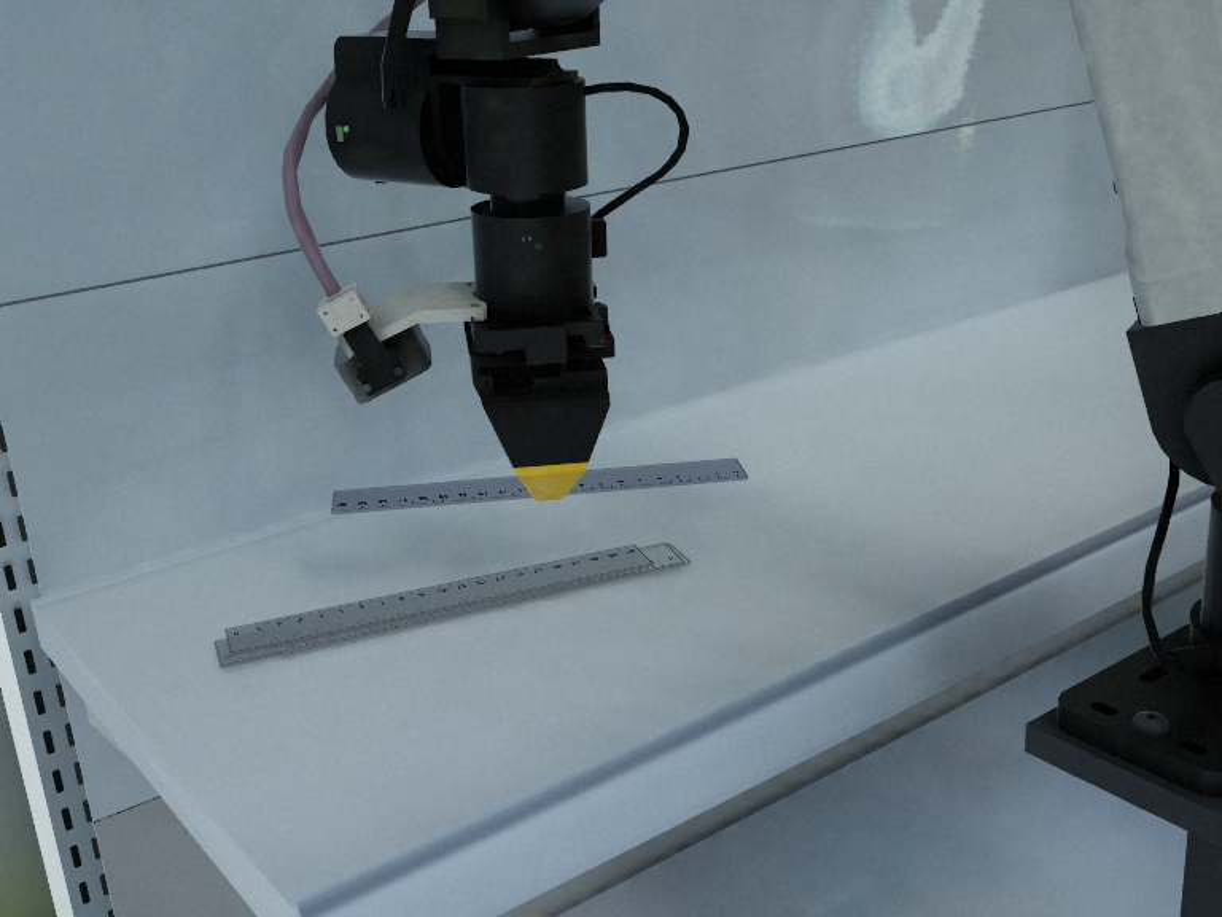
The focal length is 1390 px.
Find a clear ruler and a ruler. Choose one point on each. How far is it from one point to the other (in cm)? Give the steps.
Clear ruler: at (540, 580), depth ≈ 69.5 cm
Ruler: at (379, 495), depth ≈ 70.3 cm
Difference across the image ≈ 9.2 cm
Depth difference = 70.3 - 69.5 = 0.8 cm
Straight-line distance = √(difference across the image² + depth difference²) = √(9.2² + 0.8²) = 9.2 cm
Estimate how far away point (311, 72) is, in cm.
76.6
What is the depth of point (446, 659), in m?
0.64
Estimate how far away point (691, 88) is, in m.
0.92
